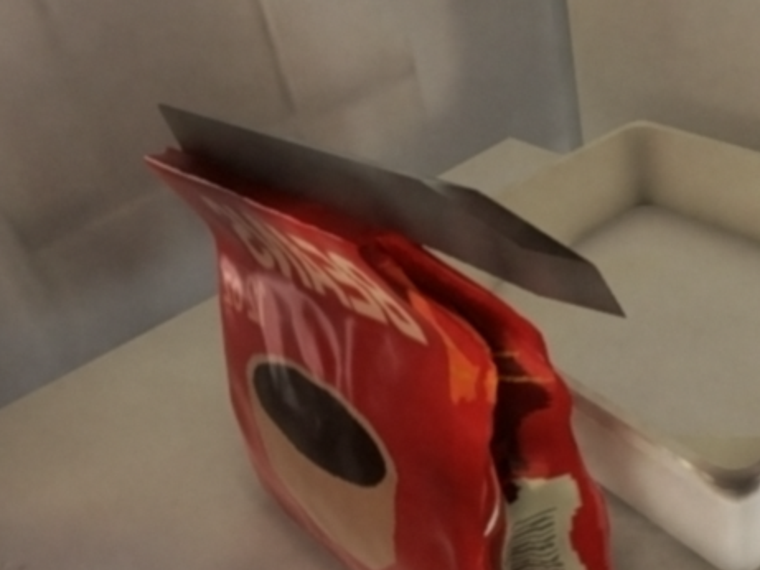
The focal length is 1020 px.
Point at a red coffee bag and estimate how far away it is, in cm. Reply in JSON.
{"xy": [333, 330], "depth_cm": 26.5}
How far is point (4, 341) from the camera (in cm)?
42.4
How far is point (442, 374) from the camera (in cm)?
23.0
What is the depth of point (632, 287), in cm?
42.5
